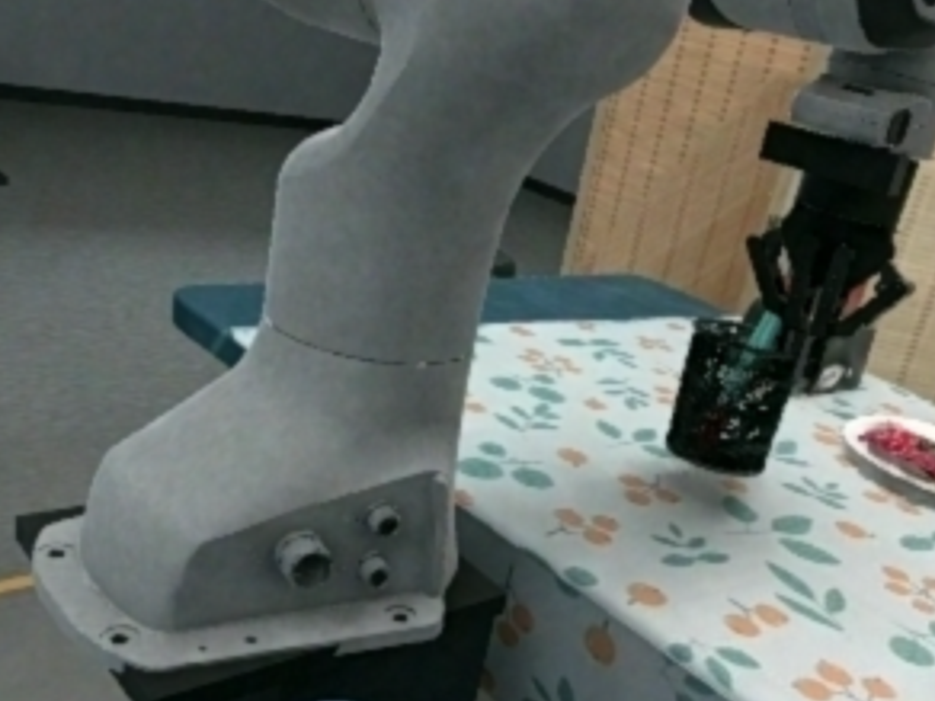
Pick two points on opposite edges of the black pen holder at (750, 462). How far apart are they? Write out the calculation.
Actual size ≈ 8.1 cm
Opposite edges: (679, 386), (783, 409)
Apparent size = √((783 − 679)² + (409 − 386)²) = 107 px
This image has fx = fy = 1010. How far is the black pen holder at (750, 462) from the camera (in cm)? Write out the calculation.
Depth = focal length × actual size ÷ apparent size = 1010 × 8.1 ÷ 107 = 76.5 cm
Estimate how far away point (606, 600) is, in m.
0.622
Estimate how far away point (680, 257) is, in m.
1.648
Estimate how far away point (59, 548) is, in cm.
51.5
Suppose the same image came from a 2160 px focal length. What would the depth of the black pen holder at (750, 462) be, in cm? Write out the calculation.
Depth = focal length × actual size ÷ apparent size = 2160 × 8.1 ÷ 107 = 163.5 cm
